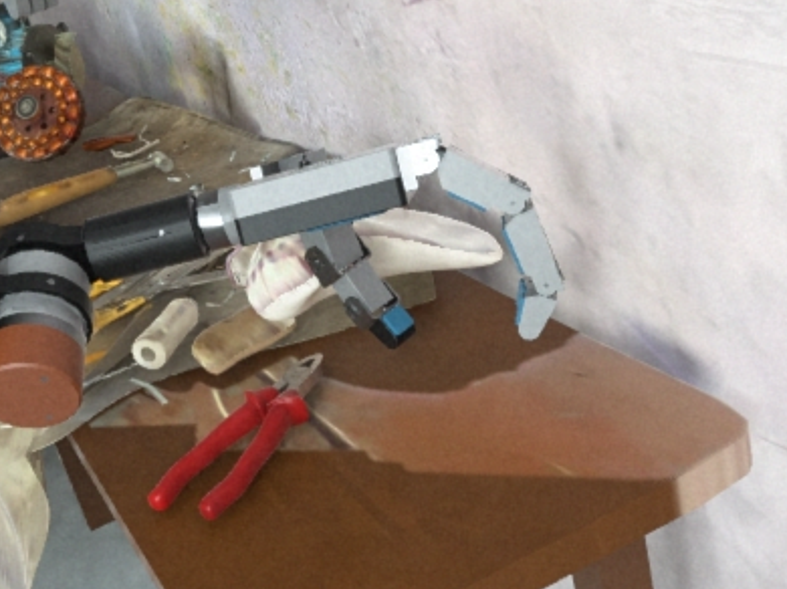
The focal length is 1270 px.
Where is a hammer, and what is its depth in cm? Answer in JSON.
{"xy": [37, 198], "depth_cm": 147.4}
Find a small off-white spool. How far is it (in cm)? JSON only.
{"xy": [168, 325], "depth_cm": 105.6}
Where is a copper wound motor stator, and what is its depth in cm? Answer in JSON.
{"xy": [23, 136], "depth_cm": 166.7}
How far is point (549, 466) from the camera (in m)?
0.798
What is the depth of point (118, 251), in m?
0.865
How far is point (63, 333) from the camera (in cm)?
82.5
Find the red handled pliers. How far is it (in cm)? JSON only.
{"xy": [261, 404], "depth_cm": 91.9}
